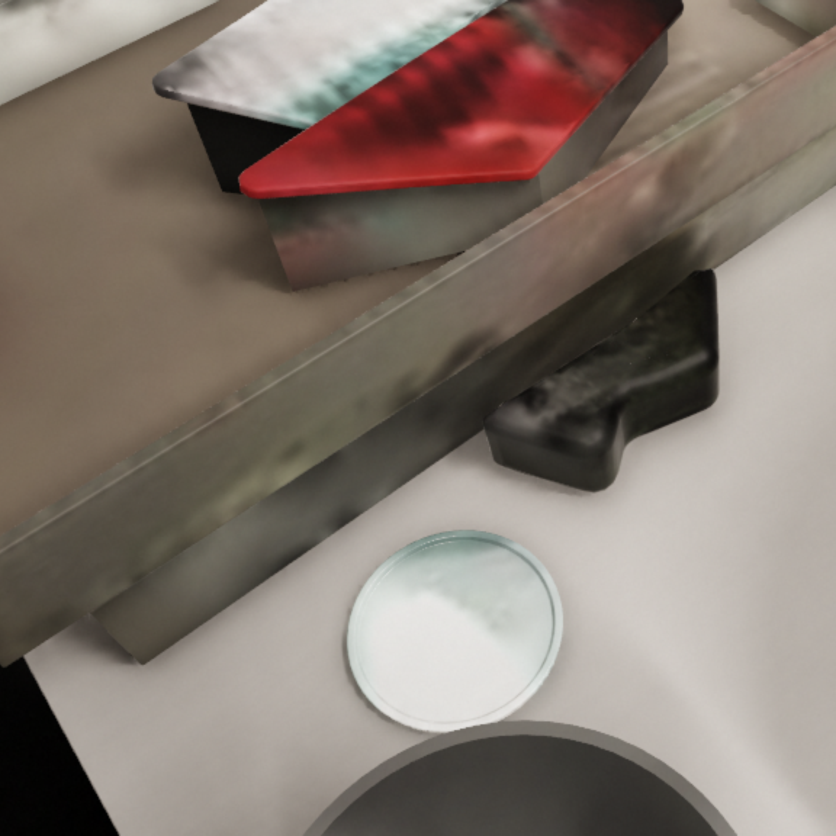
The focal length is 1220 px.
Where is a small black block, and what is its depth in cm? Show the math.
Pixel: (585, 402)
Edges: (517, 471), (718, 333)
Span in pixels = sqrt((718 - 517)**2 + (471 - 333)**2) = 244 px
Physical span ~ 9.2 cm
Distance = focal length * physical span / span in pixels = 1220 * 9.2 / 244 = 46.0 cm
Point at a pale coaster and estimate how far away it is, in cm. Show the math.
Pixel: (484, 620)
Edges: (348, 652), (561, 607)
Span in pixels = sqrt((561 - 348)**2 + (652 - 607)**2) = 218 px
Physical span ~ 7.7 cm
Distance = focal length * physical span / span in pixels = 1220 * 7.7 / 218 = 43.1 cm
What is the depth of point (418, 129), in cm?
43.0
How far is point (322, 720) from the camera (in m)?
0.42
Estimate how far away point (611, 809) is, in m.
0.34
